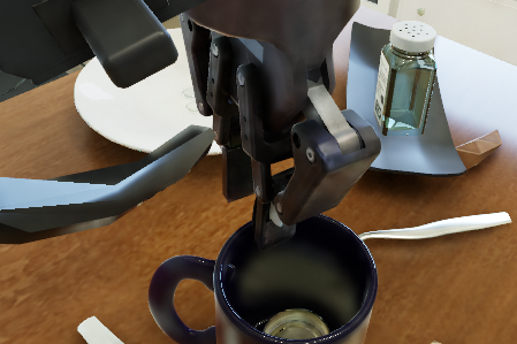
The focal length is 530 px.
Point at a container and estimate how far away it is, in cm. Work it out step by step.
Position in the image: (398, 78)
Edge pixels: (376, 87), (431, 95)
Size in pixels = √((431 − 376)² + (95 − 87)²) = 56 px
True size ≈ 5.3 cm
Depth = focal length × true size / size in pixels = 530 × 5.3 / 56 = 50.2 cm
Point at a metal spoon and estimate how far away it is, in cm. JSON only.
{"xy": [415, 231], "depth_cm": 40.7}
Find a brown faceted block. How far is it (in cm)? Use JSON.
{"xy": [478, 152], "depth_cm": 48.4}
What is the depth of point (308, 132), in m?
0.190
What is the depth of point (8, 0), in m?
0.091
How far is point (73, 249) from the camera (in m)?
0.376
